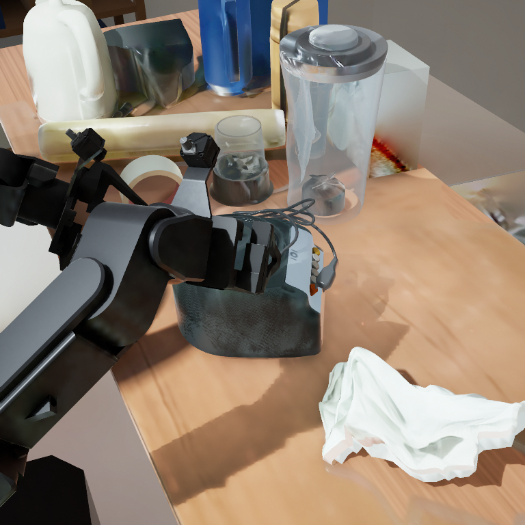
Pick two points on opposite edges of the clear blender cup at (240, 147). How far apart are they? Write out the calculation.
Physical size ≈ 10.3 cm
Opposite edges: (240, 114), (240, 181)
Size in the image = 181 - 114 = 67 px
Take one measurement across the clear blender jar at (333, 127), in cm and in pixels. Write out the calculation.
Physical size ≈ 27.7 cm
Opposite edges: (333, 24), (333, 224)
Size in the image = 224 - 24 = 200 px
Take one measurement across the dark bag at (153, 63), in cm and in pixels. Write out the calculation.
Physical size ≈ 15.7 cm
Opposite edges: (144, 23), (163, 106)
Size in the image = sqrt((163 - 144)^2 + (106 - 23)^2) = 85 px
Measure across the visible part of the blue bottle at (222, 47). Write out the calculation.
Physical size ≈ 9.3 cm
Opposite edges: (201, 48), (251, 46)
Size in the image = sqrt((251 - 201)^2 + (48 - 46)^2) = 50 px
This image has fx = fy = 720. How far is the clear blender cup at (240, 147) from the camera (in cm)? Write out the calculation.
Depth = focal length * physical size / size in the image = 720 * 10.3 / 67 = 110.7 cm
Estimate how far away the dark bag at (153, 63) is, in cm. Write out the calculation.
Depth = focal length * physical size / size in the image = 720 * 15.7 / 85 = 133.0 cm
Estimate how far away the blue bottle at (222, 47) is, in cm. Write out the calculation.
Depth = focal length * physical size / size in the image = 720 * 9.3 / 50 = 133.9 cm
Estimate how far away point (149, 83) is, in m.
1.323
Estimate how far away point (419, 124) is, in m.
1.104
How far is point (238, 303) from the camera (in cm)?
79.5
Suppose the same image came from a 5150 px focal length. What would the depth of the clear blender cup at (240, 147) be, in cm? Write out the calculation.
Depth = focal length * physical size / size in the image = 5150 * 10.3 / 67 = 791.7 cm
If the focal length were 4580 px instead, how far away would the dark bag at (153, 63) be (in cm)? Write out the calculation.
Depth = focal length * physical size / size in the image = 4580 * 15.7 / 85 = 846.0 cm
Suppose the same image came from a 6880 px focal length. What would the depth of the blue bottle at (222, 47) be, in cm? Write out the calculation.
Depth = focal length * physical size / size in the image = 6880 * 9.3 / 50 = 1279.7 cm
